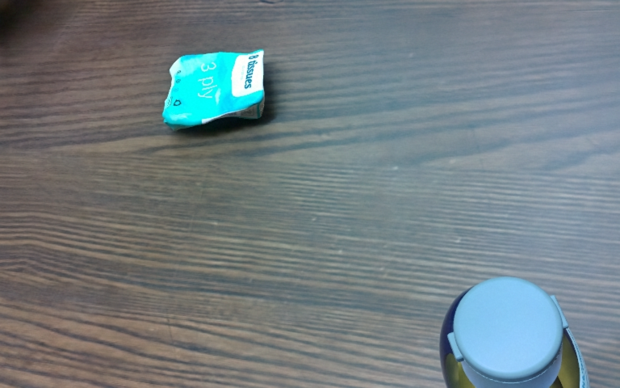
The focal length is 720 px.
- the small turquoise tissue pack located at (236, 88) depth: 45.1 cm
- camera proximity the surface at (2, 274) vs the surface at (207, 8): the surface at (2, 274)
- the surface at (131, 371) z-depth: 40.4 cm
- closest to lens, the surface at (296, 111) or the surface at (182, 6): the surface at (296, 111)
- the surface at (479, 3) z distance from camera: 46.6 cm
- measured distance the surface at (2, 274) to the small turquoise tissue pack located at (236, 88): 19.1 cm
